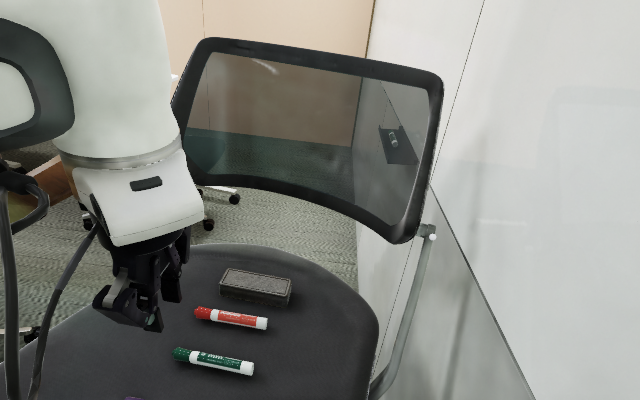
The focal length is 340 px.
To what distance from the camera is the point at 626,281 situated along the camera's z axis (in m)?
0.26

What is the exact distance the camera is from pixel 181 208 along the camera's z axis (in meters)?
0.24

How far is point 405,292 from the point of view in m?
0.86

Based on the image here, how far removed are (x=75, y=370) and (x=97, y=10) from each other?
47.8 centimetres

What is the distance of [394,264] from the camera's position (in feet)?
3.35

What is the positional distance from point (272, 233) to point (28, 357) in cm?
162.6

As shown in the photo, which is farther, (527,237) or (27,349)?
(27,349)

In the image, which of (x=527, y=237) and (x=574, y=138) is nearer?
(x=574, y=138)

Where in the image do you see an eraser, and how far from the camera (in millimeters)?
[238, 283], 609 millimeters

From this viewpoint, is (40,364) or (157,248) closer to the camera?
(40,364)

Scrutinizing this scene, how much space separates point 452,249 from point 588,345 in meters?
0.32

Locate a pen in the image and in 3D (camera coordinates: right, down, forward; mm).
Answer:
(246, 369), at (-103, 237, 473)

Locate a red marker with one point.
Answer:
[220, 313]

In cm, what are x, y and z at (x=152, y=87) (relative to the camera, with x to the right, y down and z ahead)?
(-11.5, -7.7, 23.2)

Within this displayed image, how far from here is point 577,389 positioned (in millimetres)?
291

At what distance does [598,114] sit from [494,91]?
0.750ft

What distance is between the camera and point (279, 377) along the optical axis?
488 millimetres

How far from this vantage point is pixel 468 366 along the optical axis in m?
0.49

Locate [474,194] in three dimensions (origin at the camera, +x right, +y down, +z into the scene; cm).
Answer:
(24.5, -0.9, 53.6)

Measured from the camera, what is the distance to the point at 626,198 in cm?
26.3
